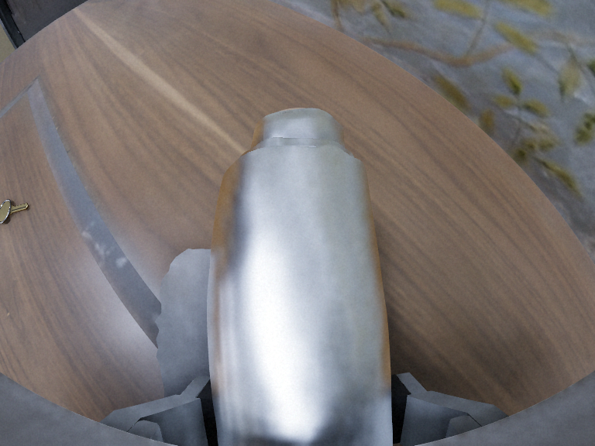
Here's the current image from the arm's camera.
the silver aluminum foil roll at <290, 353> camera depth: 5 cm
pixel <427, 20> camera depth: 15 cm
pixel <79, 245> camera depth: 13 cm
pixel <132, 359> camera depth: 11 cm
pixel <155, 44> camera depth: 20 cm
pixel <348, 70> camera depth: 20 cm
